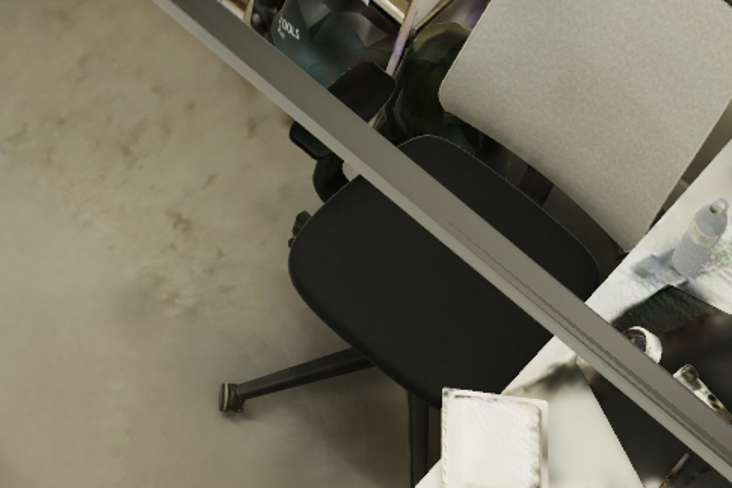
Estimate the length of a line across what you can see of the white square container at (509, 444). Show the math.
Actual size ≈ 16.8 cm
Opposite edges: (442, 450), (547, 452)
Size in pixels = √((547 - 442)² + (452 - 450)²) = 105 px
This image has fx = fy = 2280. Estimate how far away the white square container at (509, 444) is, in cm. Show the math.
Distance = focal length × actual size / size in pixels = 2280 × 16.8 / 105 = 364.8 cm
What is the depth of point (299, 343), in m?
4.452
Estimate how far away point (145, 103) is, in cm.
463.1
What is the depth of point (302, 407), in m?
4.392
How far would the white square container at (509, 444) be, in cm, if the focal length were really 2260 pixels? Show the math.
Distance = focal length × actual size / size in pixels = 2260 × 16.8 / 105 = 361.6 cm
